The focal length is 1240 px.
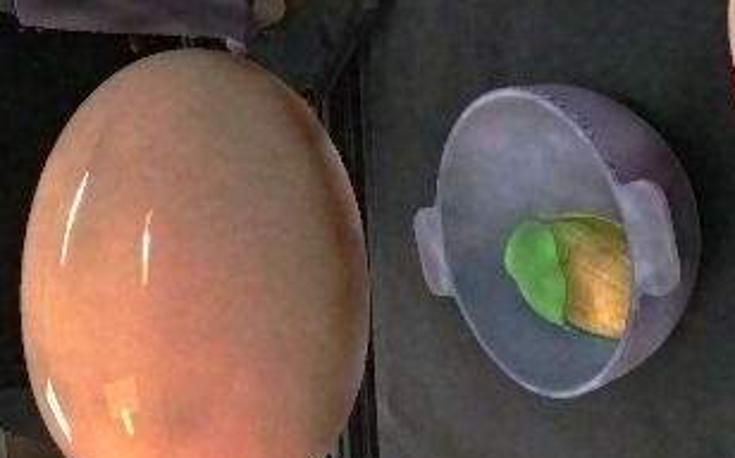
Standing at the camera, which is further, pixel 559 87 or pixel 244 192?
pixel 559 87

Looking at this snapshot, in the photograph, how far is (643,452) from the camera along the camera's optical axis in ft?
1.689

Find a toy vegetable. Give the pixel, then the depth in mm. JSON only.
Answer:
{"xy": [535, 273], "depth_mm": 471}

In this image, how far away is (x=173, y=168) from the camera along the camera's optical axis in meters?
0.137

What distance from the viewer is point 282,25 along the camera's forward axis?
0.648 meters

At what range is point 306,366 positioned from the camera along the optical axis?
145 mm

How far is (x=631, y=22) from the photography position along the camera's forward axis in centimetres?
46.7

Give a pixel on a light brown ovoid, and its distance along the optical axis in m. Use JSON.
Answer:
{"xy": [151, 254], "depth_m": 0.137}

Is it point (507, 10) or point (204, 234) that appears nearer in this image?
point (204, 234)

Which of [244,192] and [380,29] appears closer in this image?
[244,192]

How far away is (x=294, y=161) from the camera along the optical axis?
0.143m

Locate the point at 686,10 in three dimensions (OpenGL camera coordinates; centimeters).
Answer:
(11.5, 7.9, -44.1)

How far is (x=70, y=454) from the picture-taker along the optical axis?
0.501ft

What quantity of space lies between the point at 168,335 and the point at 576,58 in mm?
385

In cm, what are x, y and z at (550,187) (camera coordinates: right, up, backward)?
(7.7, 1.8, -51.9)

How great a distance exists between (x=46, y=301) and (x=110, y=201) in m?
0.015

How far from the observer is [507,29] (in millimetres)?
535

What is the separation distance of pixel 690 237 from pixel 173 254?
32.6cm

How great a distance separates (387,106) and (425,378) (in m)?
0.146
